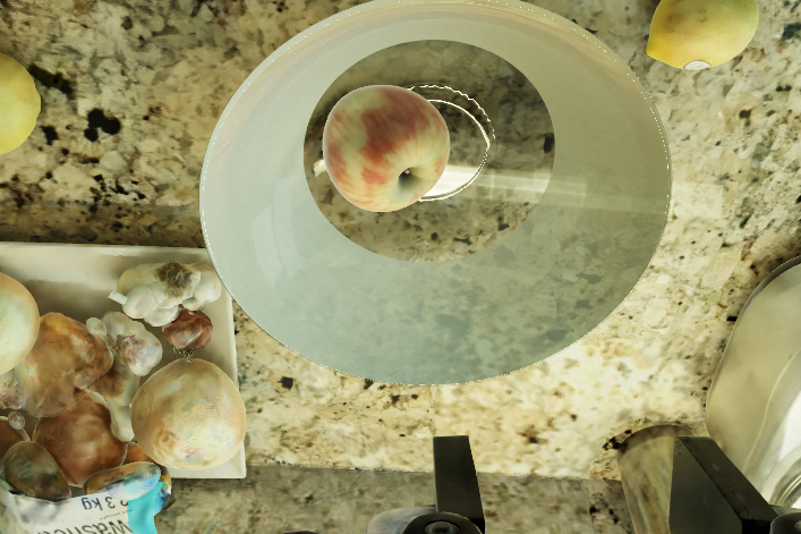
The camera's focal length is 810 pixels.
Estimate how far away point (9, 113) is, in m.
0.505
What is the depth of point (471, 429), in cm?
79.7
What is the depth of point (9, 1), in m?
0.510
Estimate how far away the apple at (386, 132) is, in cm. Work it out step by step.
True size ≈ 8.1 cm
Endpoints: (386, 85), (386, 211)
Apparent size = 211 − 85 = 126 px
Depth = focal length × true size ÷ apparent size = 810 × 8.1 ÷ 126 = 52.1 cm
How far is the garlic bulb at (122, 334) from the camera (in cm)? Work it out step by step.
True size ≈ 6.0 cm
Endpoints: (102, 314), (154, 366)
Apparent size = √((154 − 102)² + (366 − 314)²) = 74 px
Depth = focal length × true size ÷ apparent size = 810 × 6.0 ÷ 74 = 65.7 cm
